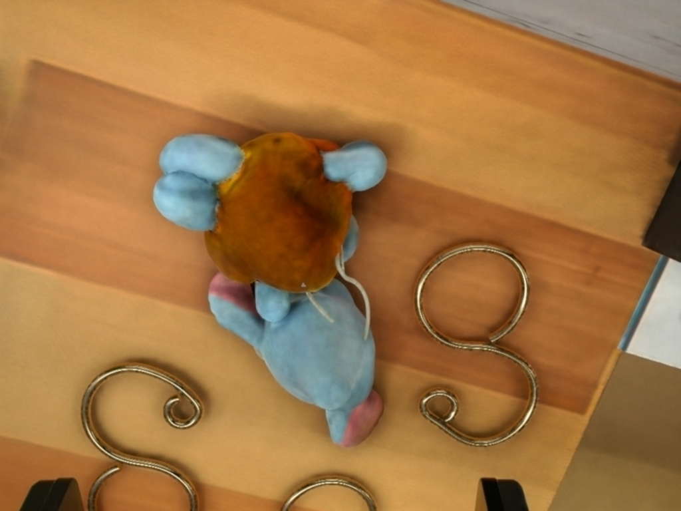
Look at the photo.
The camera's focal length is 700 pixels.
(1) Need to align with pixel column 418, row 57: what's my horizontal and vertical correction?
Solution: Right 34mm and up 60mm
(2) For this frame, decide whether the end effector is aligned with the metal wire hook located at column 426, row 325 to within 20mm.
Solution: No
(3) The gripper must shift which way to line up with pixel column 403, row 272, left or right?
Solution: Right
(4) Within 30mm, is the end effector aimed at pixel column 403, row 424?
Solution: No
(5) With respect to the gripper, is the metal hook located at column 171, row 421 located on the left or on the right?
Solution: Left
